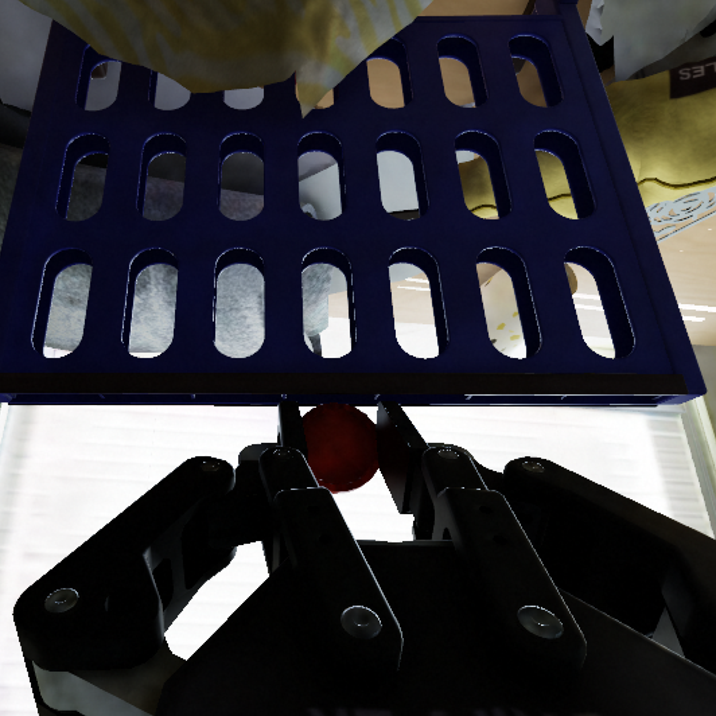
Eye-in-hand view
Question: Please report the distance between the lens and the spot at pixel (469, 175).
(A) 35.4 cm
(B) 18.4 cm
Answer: (A) 35.4 cm

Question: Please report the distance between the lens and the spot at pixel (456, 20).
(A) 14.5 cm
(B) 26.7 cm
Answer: (B) 26.7 cm

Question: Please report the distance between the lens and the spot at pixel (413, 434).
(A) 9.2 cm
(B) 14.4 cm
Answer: (B) 14.4 cm

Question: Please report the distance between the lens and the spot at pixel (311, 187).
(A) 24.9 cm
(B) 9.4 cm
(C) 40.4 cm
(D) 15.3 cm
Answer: (C) 40.4 cm

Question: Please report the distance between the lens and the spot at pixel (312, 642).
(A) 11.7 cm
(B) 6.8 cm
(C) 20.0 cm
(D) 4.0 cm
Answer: (B) 6.8 cm

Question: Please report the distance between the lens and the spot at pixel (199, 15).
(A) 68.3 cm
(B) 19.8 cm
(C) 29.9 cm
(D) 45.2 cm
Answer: (B) 19.8 cm

